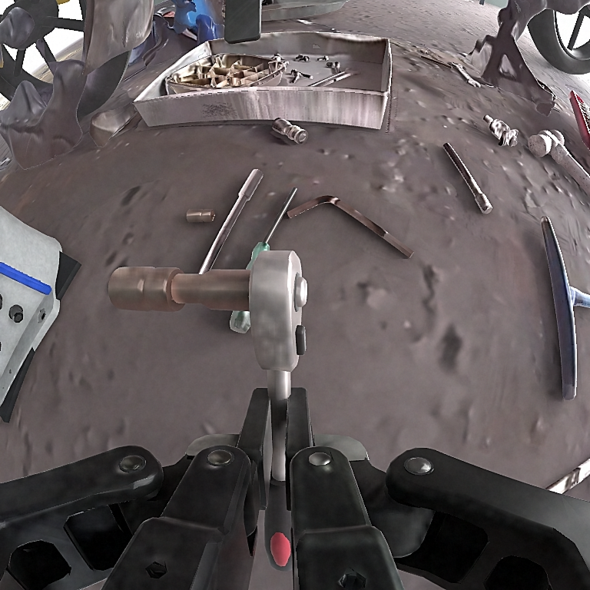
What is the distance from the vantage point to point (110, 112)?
33.7 cm

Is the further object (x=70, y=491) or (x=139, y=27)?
(x=139, y=27)

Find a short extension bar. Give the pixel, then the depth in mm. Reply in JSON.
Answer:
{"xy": [217, 282], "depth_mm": 79}

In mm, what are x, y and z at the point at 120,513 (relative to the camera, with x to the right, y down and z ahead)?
(-41, 51, 47)

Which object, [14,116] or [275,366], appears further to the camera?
[14,116]

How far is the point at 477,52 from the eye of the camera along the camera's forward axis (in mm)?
371

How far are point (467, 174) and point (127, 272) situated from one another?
0.312 meters

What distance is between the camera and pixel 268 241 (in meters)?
0.236

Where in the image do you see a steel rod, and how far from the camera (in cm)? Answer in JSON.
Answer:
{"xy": [223, 234], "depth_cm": 24.3}

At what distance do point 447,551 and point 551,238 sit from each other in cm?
29.5

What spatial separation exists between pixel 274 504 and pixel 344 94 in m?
0.351

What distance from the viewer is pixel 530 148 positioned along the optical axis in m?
0.277

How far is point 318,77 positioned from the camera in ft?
1.213

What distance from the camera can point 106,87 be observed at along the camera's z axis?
356mm

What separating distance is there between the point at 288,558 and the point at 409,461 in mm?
103

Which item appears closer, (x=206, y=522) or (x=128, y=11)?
(x=206, y=522)

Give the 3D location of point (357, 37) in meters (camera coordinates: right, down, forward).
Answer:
(0.105, -0.432, 0.353)

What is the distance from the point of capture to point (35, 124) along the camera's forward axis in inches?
12.60

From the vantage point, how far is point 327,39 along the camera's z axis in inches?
14.63
